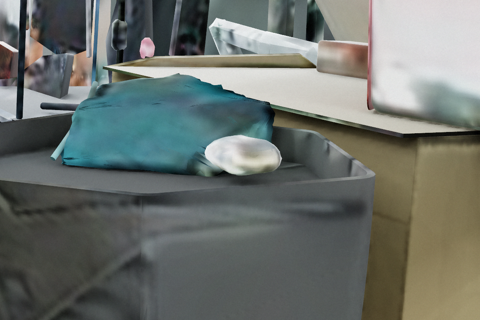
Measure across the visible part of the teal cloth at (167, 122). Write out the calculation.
True size ≈ 19.3 cm
Edge pixels: (72, 115), (272, 131)
Size in the image = √((272 - 72)² + (131 - 115)²) = 201 px
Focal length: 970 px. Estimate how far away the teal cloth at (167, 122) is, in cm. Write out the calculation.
Distance from the camera = focal length × true size / size in the image = 970 × 19.3 / 201 = 93.1 cm
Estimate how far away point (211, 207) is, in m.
0.71
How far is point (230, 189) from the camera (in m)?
0.71
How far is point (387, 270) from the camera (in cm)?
94.0
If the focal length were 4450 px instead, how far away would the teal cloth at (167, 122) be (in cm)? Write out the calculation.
Distance from the camera = focal length × true size / size in the image = 4450 × 19.3 / 201 = 427.3 cm
